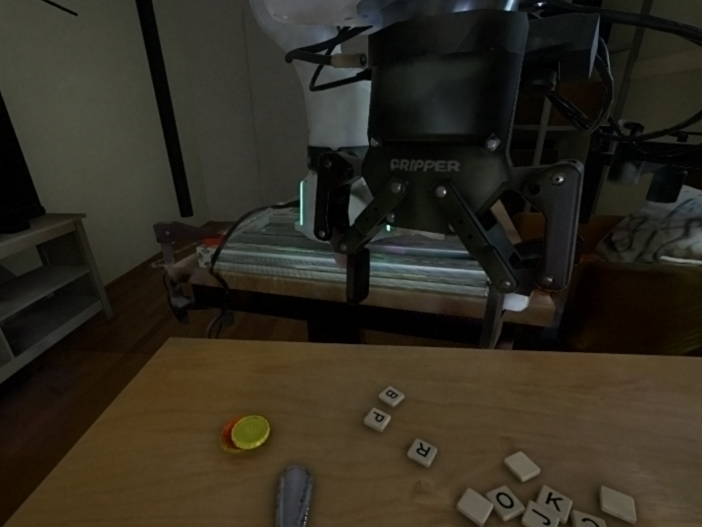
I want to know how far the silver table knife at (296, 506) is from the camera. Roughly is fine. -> 24 cm
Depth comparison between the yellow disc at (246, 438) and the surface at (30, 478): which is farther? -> the surface at (30, 478)
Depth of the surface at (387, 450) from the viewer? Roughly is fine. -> 30 cm
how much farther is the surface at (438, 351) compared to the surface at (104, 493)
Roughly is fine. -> 17 cm
